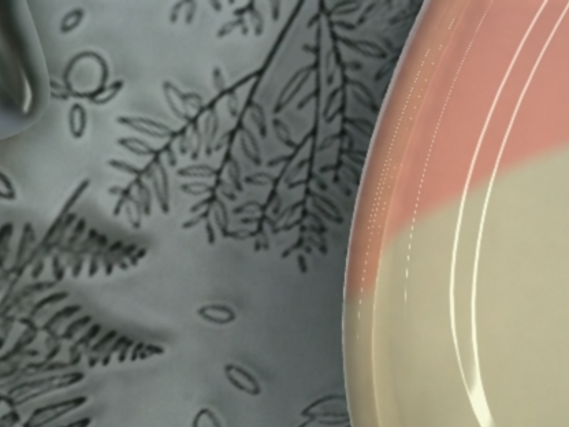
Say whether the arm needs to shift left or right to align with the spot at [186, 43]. My answer: left.
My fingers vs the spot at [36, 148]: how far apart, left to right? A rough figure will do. I'd say 6 cm to the left.
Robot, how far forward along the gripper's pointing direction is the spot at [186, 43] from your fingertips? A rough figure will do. Still 7 cm.
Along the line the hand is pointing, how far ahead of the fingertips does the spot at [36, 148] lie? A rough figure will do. That'd be 5 cm.
